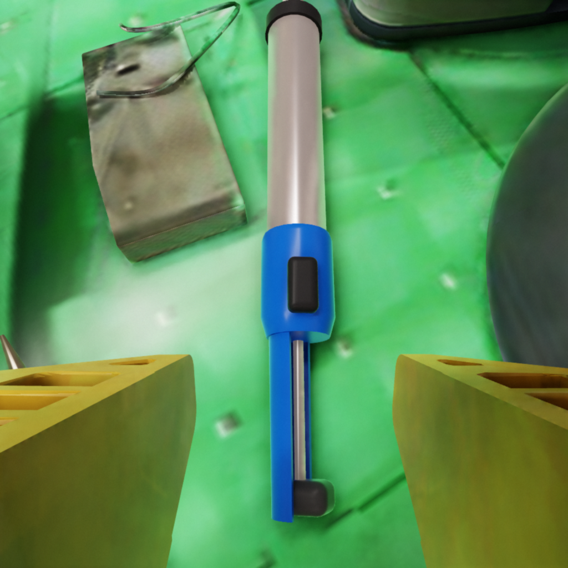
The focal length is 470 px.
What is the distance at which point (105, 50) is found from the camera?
178mm

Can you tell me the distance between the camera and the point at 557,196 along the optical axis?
5.31 inches

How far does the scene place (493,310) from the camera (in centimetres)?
15.3

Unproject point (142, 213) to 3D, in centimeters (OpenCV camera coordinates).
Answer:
(-4.7, -2.3, 15.6)

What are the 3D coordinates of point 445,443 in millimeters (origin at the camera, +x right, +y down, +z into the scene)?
(21, 20, 61)

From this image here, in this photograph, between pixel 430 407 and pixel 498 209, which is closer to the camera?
pixel 430 407

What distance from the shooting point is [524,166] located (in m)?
0.154

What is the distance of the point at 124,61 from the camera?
0.578ft

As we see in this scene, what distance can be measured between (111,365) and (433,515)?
0.164ft

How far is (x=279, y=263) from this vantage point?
0.476ft

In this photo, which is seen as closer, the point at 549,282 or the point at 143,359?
the point at 143,359

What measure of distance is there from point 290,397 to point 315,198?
64 mm

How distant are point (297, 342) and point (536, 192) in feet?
0.280

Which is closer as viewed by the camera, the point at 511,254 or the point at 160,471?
the point at 160,471

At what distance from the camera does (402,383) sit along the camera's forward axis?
80 millimetres

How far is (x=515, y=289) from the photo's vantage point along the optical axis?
0.143 meters

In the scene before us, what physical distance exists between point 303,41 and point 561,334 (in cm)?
13.1

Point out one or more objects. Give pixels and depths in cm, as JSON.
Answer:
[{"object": "grey-brown rectangular block", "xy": [142, 136], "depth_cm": 16.6}, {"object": "blue desoldering pump", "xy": [288, 274], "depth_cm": 14.0}]
